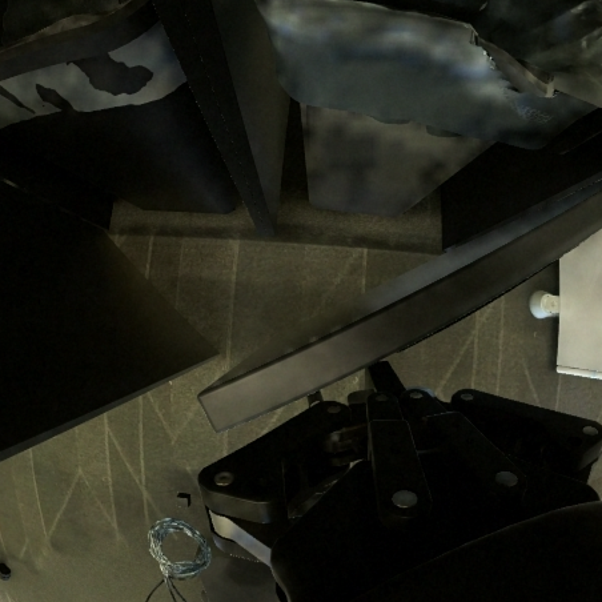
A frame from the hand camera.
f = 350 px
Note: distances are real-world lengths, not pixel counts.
straight-line distance point (103, 408) to point (509, 393)	0.93 meters
point (0, 470)/the crumpled plastic liner at (396, 115) closer to camera	the crumpled plastic liner at (396, 115)
range to point (205, 235)	0.84 meters
point (16, 478) range from camera	0.79 meters
point (509, 393) z-depth	0.82 meters
camera range to point (489, 380)	0.82 meters
